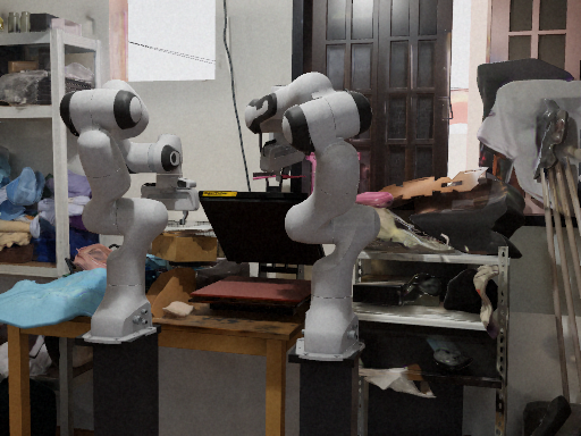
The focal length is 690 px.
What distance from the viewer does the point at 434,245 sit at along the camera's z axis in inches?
93.52

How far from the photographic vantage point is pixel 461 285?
2.337 meters

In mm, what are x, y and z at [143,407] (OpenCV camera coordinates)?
(-426, 547, 2009)

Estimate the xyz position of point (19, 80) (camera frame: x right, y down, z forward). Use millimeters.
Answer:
(-1079, -550, 2765)

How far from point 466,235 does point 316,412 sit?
2.902 ft

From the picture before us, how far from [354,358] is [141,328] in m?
0.639

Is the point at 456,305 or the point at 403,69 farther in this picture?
the point at 403,69

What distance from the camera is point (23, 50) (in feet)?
9.950

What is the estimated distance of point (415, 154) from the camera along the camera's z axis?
2761 millimetres

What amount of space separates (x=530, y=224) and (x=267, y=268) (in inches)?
39.18

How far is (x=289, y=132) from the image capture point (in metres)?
1.616

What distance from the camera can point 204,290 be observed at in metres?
2.338

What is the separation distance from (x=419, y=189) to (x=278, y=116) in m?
0.870

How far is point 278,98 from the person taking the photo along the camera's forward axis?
1815 mm

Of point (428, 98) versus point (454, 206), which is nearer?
point (454, 206)

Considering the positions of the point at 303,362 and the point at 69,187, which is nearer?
the point at 303,362

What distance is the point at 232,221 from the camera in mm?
2414
